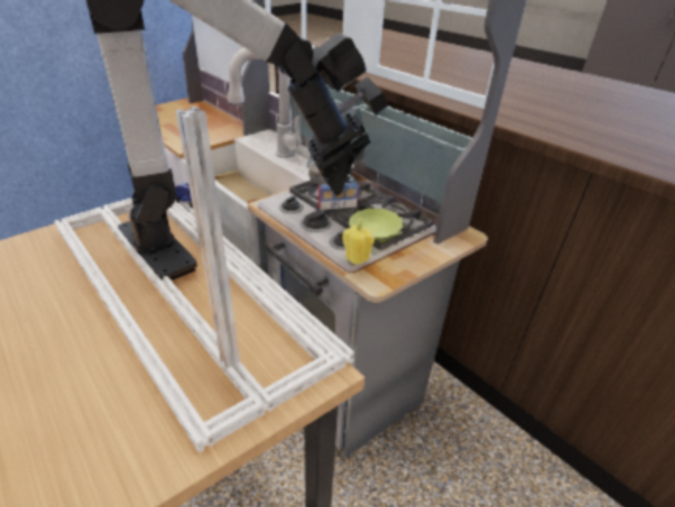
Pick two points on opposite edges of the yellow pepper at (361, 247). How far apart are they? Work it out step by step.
Actual size ~ 6.1 cm
Endpoints: (347, 229), (369, 257)
Size in pixels = sqrt((369 - 347)**2 + (257 - 229)**2) = 36 px
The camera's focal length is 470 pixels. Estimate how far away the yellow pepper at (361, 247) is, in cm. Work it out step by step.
Distance from the camera = focal length * actual size / size in pixels = 470 * 6.1 / 36 = 79.6 cm
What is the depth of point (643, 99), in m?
0.989
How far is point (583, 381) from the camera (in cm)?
96.8
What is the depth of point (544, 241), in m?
0.915
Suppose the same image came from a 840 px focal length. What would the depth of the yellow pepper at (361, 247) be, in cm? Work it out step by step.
Distance from the camera = focal length * actual size / size in pixels = 840 * 6.1 / 36 = 142.3 cm
